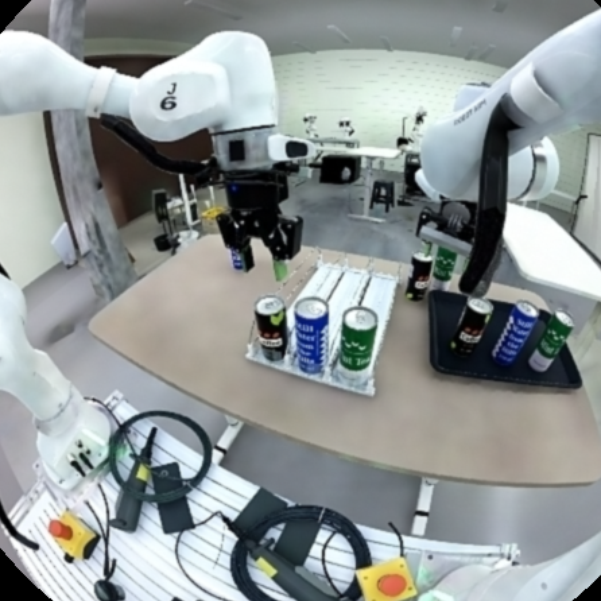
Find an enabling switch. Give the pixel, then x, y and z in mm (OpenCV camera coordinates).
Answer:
[303,592], at (-2, 439, 254)

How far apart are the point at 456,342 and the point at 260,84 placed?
53.9cm

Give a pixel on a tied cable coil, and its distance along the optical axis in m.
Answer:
(111, 454), 0.439 m

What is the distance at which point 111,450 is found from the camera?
17.56 inches

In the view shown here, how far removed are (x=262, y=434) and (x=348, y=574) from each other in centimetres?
103.4

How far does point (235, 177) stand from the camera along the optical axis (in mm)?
321

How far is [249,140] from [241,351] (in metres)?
0.39

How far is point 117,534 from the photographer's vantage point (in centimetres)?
33.1

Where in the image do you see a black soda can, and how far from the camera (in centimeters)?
(415, 276), 60.5 centimeters

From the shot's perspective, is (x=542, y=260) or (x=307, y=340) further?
(x=542, y=260)

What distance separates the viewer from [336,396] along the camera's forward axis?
44.8cm

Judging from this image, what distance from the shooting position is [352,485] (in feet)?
3.42

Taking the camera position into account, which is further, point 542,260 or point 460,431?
point 542,260

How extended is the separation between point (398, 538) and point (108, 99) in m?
0.83

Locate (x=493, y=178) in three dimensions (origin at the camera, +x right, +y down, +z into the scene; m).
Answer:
(0.144, -0.090, 0.158)

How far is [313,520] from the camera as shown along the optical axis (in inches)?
15.18

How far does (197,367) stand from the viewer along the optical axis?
508 mm

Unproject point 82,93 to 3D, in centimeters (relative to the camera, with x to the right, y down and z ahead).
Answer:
(-29.8, -27.1, 21.7)

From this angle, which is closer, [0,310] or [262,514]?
[0,310]

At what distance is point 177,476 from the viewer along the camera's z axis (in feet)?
1.49
